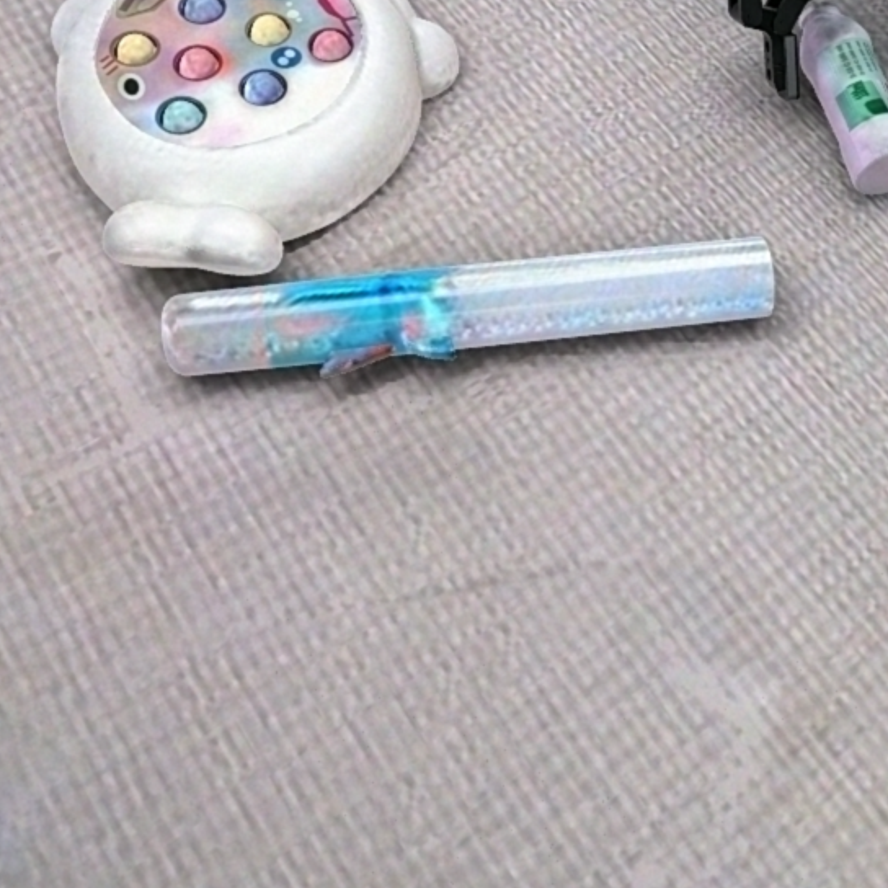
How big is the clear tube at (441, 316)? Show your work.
Actual size ~ 30.5 cm
Edge pixels: (163, 345), (773, 282)
Size in pixels = sqrt((773 - 163)**2 + (345 - 282)**2) = 613 px
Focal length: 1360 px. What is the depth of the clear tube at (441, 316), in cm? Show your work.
Distance from the camera = focal length * actual size / size in pixels = 1360 * 30.5 / 613 = 67.7 cm
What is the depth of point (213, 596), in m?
0.64
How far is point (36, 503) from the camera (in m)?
0.65
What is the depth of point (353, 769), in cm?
60.2
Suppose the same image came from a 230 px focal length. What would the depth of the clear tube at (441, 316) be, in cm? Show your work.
Distance from the camera = focal length * actual size / size in pixels = 230 * 30.5 / 613 = 11.4 cm
